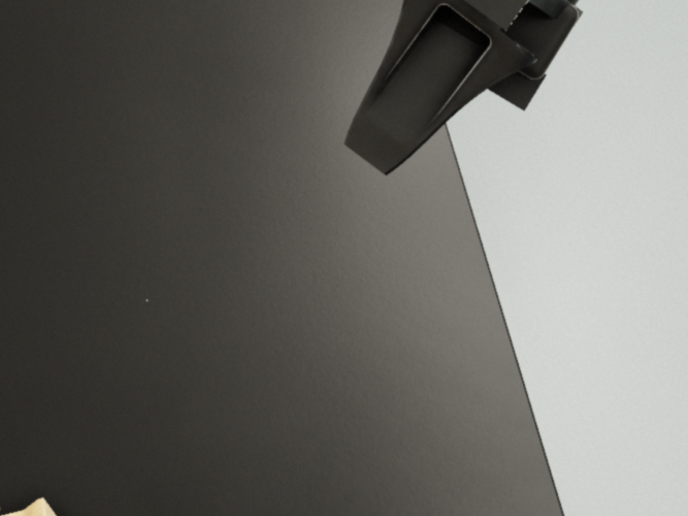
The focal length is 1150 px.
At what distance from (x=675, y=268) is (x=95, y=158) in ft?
3.398

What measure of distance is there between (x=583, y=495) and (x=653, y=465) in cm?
10.2

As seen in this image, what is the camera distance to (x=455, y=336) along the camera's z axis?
710mm

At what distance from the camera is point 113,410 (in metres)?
0.689

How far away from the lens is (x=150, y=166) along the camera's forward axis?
2.561ft

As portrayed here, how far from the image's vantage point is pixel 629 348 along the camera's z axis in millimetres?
1536

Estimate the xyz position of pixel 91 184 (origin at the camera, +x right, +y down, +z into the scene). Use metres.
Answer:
(-0.169, -0.049, 0.774)

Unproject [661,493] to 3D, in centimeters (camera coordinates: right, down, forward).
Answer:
(40.1, 29.7, 143.0)

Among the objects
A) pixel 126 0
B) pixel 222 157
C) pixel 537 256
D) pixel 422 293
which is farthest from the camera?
pixel 537 256

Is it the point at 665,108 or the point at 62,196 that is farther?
the point at 665,108

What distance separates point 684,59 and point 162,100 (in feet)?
3.956

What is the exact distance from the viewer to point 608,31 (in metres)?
1.827

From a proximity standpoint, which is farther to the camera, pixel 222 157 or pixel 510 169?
pixel 510 169

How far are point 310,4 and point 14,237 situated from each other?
278 millimetres

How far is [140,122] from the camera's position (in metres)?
0.800

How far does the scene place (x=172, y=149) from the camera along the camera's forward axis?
2.585ft

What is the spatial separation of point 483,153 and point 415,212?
3.183 feet

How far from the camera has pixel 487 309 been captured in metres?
0.720

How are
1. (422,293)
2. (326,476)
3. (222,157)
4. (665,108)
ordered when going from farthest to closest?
(665,108)
(222,157)
(422,293)
(326,476)

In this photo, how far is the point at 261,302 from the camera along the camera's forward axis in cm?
72.5

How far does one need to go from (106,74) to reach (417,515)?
0.388 meters

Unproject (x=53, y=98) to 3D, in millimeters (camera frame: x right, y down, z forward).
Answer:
(-204, -112, 812)

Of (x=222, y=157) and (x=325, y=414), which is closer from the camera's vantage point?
(x=325, y=414)
